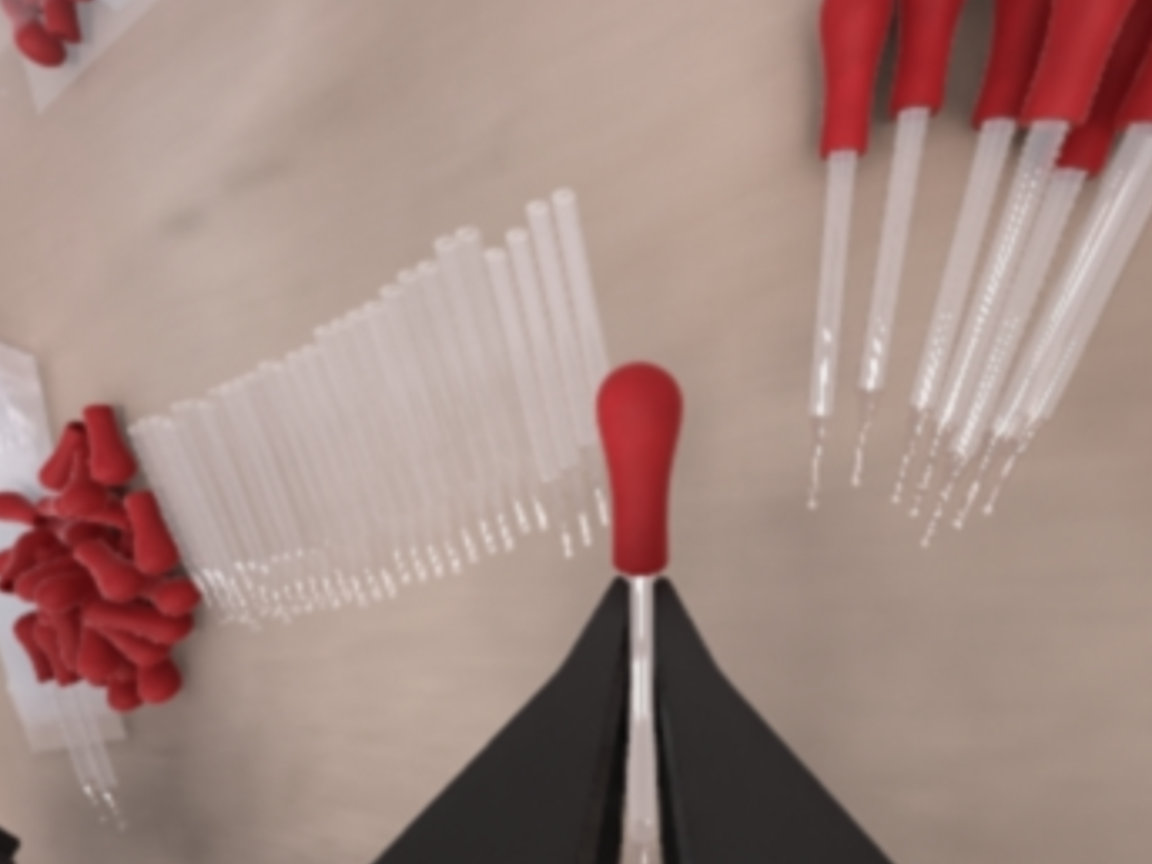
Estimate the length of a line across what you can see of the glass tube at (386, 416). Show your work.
Real size: about 9.4 cm
Edges: (352, 311), (439, 575)
Size in the image = sqrt((439 - 352)^2 + (575 - 311)^2) = 278 px
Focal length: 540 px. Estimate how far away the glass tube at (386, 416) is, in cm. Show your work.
Distance = focal length * real size / size in the image = 540 * 9.4 / 278 = 18.3 cm
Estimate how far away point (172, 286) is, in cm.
22.7
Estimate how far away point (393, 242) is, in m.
0.182
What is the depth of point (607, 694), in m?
0.064
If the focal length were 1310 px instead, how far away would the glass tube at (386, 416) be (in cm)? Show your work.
Distance = focal length * real size / size in the image = 1310 * 9.4 / 278 = 44.3 cm
